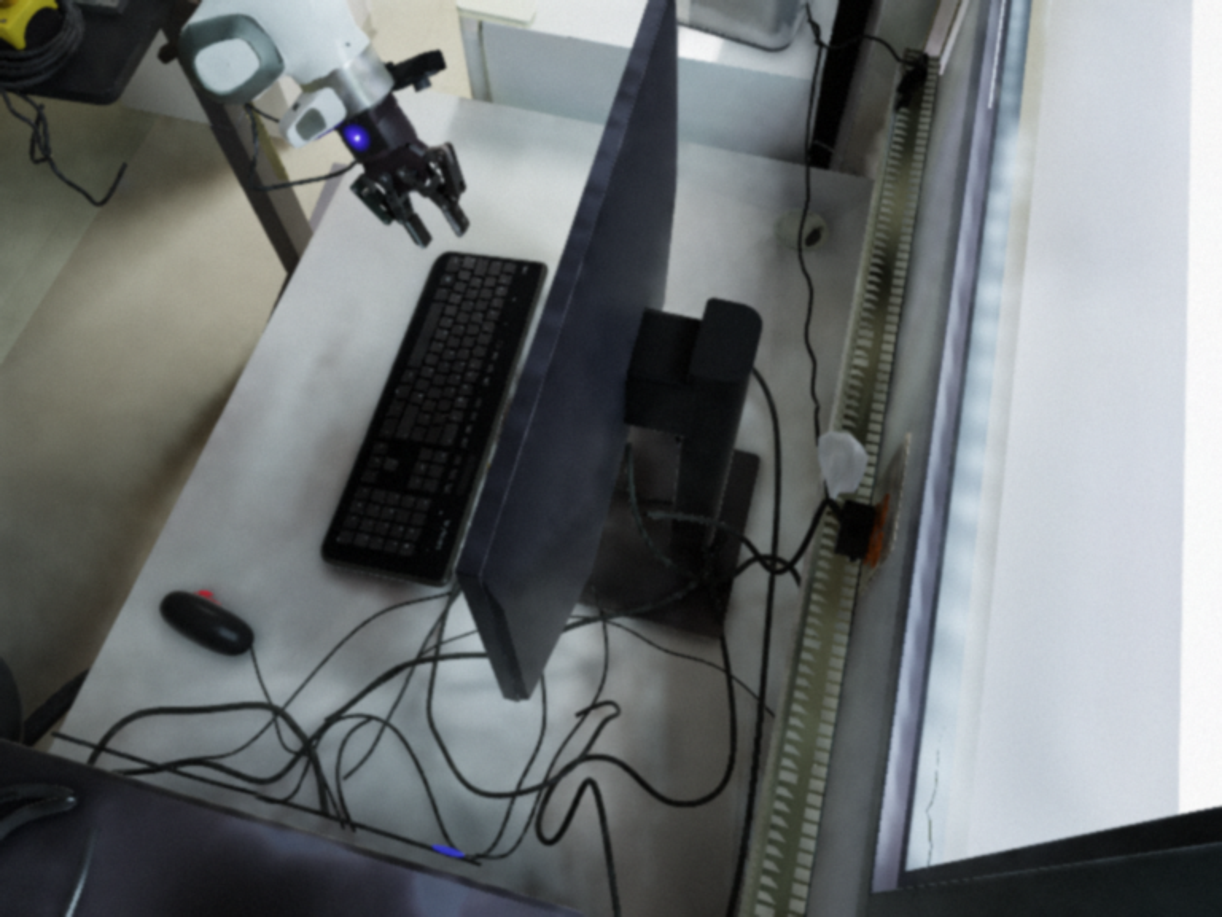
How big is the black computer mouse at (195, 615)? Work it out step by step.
Physical span ~ 10.8 cm
Edges: (168, 593), (244, 654)
Apparent span = sqrt((244 - 168)**2 + (654 - 593)**2) = 97 px
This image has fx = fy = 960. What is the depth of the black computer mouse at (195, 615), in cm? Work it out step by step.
Distance from the camera = focal length * physical span / apparent span = 960 * 10.8 / 97 = 106.9 cm
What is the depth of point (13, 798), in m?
0.545
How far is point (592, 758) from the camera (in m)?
1.016
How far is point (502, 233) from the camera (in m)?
1.328
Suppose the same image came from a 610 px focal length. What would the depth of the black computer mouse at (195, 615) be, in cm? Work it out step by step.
Distance from the camera = focal length * physical span / apparent span = 610 * 10.8 / 97 = 67.9 cm
